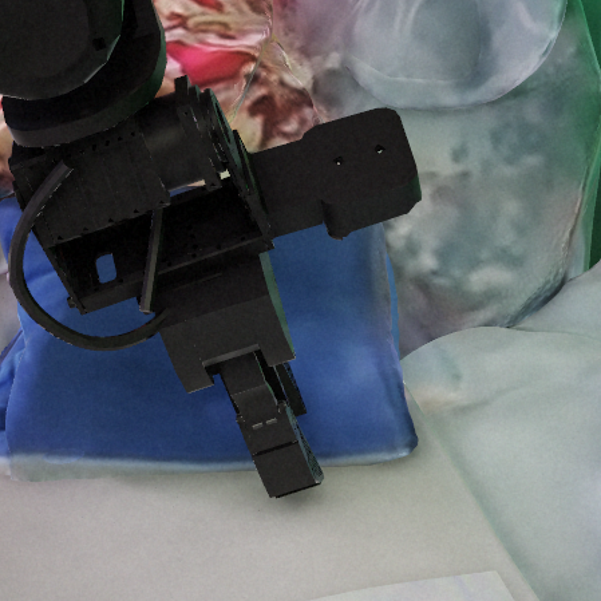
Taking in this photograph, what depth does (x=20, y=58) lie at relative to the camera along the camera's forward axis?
40.35 inches

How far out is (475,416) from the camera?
1.39 meters

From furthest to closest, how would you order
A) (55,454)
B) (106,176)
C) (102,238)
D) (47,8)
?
(55,454), (102,238), (106,176), (47,8)

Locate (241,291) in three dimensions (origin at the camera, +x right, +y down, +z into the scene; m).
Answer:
(-0.027, -0.004, 1.139)

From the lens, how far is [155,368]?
4.331ft

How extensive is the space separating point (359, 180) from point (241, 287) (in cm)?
7.4

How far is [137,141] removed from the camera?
1.08 meters

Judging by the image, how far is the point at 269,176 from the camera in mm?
1138

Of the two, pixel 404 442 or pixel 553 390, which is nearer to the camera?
pixel 404 442

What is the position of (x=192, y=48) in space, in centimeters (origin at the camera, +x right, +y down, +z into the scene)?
(-6.4, -15.0, 146.5)

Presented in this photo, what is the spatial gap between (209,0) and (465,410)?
12.08 inches

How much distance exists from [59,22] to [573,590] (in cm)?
46.5

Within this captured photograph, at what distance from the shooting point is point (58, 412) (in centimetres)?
129.7

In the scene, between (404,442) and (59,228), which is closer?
(59,228)

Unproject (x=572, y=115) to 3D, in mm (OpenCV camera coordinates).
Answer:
(167, -114, 1513)

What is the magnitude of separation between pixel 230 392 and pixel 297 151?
12.3 centimetres

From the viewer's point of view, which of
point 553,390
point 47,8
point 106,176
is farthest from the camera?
point 553,390

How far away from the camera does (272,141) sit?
1.49m

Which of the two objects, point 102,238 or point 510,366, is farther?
point 510,366

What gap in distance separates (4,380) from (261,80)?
26.1cm

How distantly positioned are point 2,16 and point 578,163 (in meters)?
0.57

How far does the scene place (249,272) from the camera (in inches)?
45.03

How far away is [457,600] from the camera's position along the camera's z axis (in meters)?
1.23
